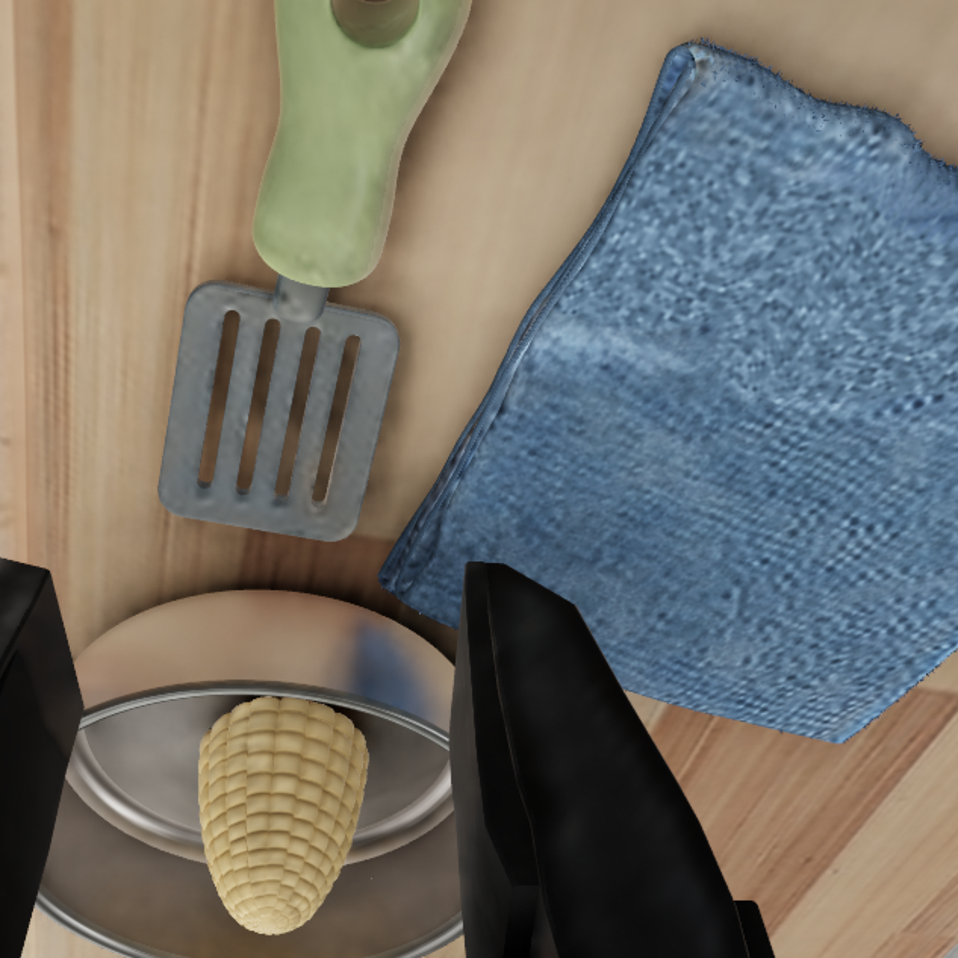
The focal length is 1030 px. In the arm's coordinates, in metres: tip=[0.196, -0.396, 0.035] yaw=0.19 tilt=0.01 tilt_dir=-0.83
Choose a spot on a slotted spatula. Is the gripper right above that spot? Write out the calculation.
Slotted spatula: at (314, 176)
Spot straight below the gripper: (294, 366)
Offset right in the picture: about 0.005 m
Offset up in the picture: about 0.033 m
Picture right, in the arm's axes = (cos(yaw), sin(yaw)) = (cos(0.19), sin(0.19)) = (0.982, 0.189)
Picture up, in the arm's axes = (-sin(yaw), cos(yaw)) = (-0.189, 0.982)
Move = offset right * picture right + offset up * picture up = 0.005 * (0.982, 0.189) + 0.033 * (-0.189, 0.982) = (-0.001, 0.033) m
Goal = tip + move = (0.196, -0.396) + (-0.001, 0.033) = (0.195, -0.363) m
Distance to move = sqrt((-0.001)^2 + 0.033^2) = 0.033 m
Lined up (within 0.02 m)? 0.033 >= 0.02, so no
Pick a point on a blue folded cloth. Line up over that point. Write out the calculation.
Blue folded cloth: at (739, 510)
Spot straight below the gripper: (294, 366)
Offset right in the picture: about 0.073 m
Offset up in the picture: about -0.029 m
Picture right, in the arm's axes = (cos(yaw), sin(yaw)) = (cos(0.19), sin(0.19)) = (0.982, 0.189)
Picture up, in the arm's axes = (-sin(yaw), cos(yaw)) = (-0.189, 0.982)
Move = offset right * picture right + offset up * picture up = 0.073 * (0.982, 0.189) + (-0.029) * (-0.189, 0.982) = (0.077, -0.015) m
Goal = tip + move = (0.196, -0.396) + (0.077, -0.015) = (0.273, -0.411) m
Distance to move = sqrt(0.077^2 + (-0.015)^2) = 0.078 m
Lined up to begin with (within 0.02 m)? 0.078 >= 0.02, so no
